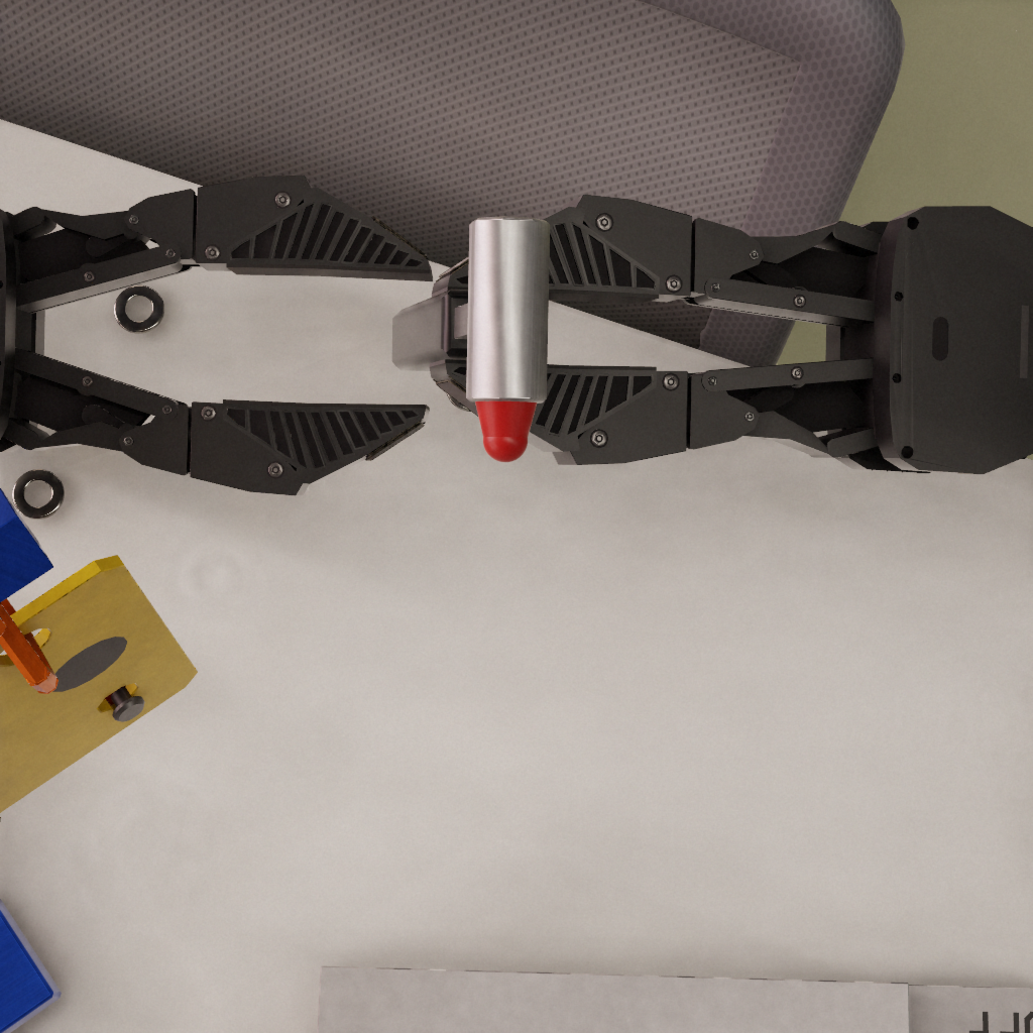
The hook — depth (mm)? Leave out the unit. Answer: 531
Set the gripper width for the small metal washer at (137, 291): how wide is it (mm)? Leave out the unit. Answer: 20
